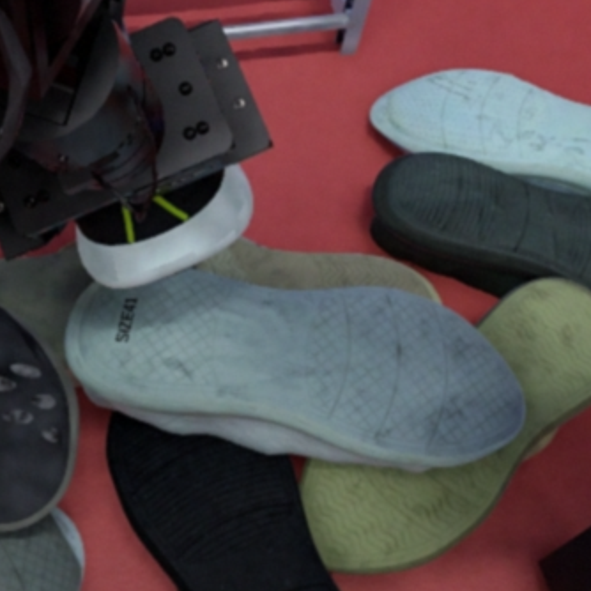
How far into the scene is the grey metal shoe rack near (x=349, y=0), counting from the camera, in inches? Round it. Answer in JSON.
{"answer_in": 30}
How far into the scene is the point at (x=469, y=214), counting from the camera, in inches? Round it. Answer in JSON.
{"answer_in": 26}
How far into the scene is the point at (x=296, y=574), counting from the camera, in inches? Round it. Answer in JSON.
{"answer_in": 20}
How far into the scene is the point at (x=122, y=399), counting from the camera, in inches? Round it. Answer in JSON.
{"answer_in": 20}
